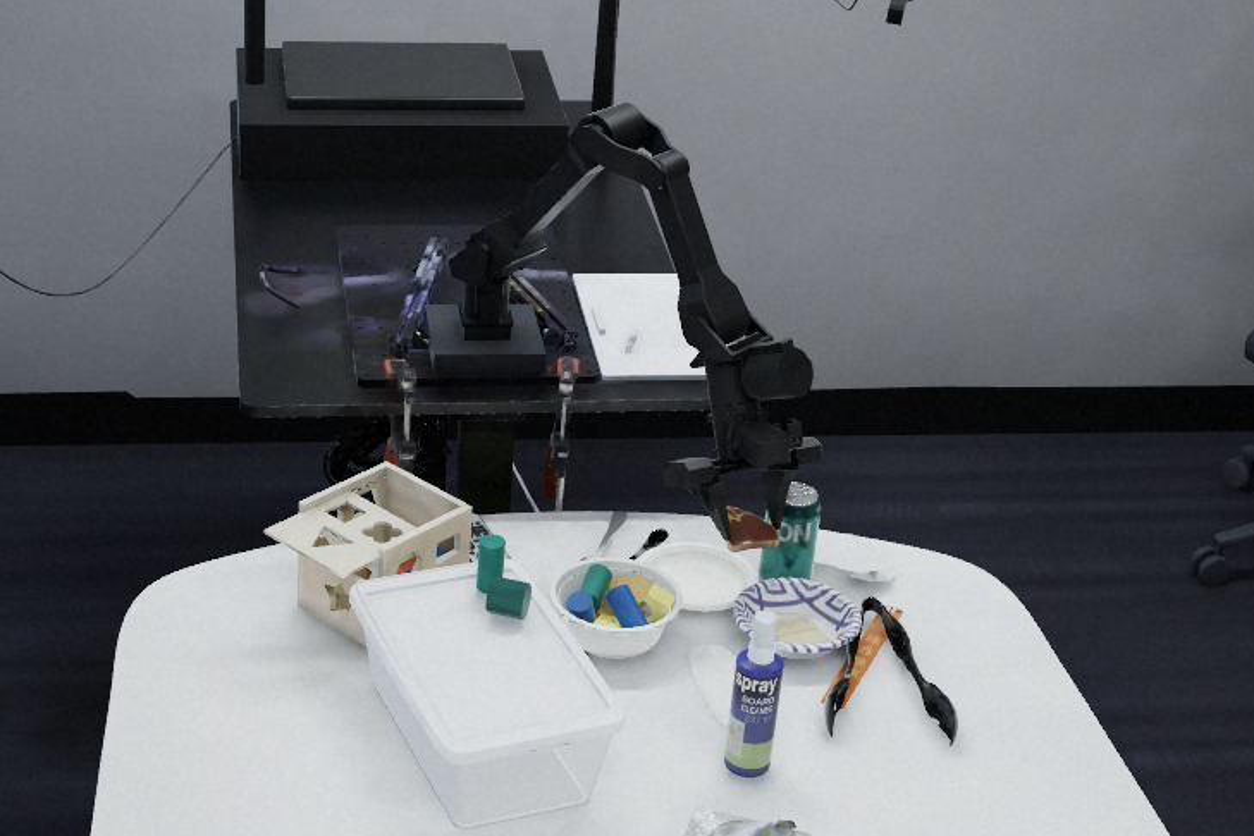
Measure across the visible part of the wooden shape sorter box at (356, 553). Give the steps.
Real size ≈ 21.0 cm
Edge pixels: (297, 602), (436, 488)
Size in the image = sqrt((436 - 297)^2 + (602 - 488)^2) = 180 px
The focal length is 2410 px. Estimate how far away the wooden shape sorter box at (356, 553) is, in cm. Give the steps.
Depth = focal length * real size / size in the image = 2410 * 21.0 / 180 = 281.2 cm
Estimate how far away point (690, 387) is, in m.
3.043
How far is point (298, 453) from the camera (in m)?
4.598
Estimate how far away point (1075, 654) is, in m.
4.212
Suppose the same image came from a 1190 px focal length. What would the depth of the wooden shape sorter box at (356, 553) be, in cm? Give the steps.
Depth = focal length * real size / size in the image = 1190 * 21.0 / 180 = 138.8 cm
